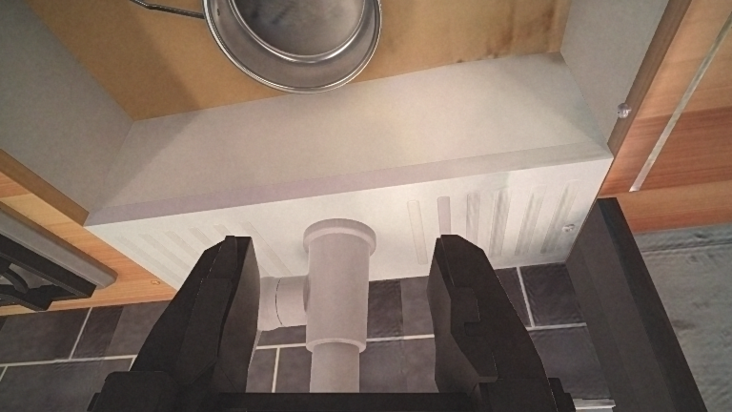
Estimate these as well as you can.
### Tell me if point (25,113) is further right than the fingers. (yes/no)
No.

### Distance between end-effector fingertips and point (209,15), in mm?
174 mm away.

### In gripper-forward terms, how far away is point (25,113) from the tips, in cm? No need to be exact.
13 cm or so.

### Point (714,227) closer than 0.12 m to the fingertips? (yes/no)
No.

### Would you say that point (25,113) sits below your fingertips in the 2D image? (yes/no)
No.

